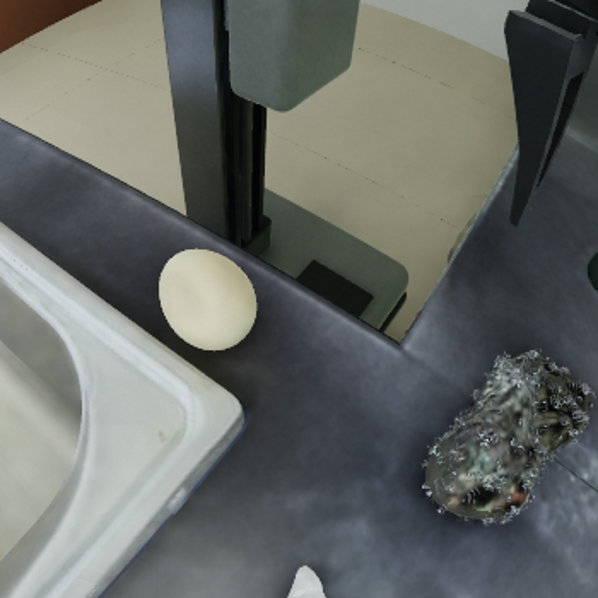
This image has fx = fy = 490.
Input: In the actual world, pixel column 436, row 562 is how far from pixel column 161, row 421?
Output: about 14.4 cm
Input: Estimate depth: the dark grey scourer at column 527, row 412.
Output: about 21.2 cm
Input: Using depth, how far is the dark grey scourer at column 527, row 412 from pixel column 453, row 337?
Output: about 6.4 cm
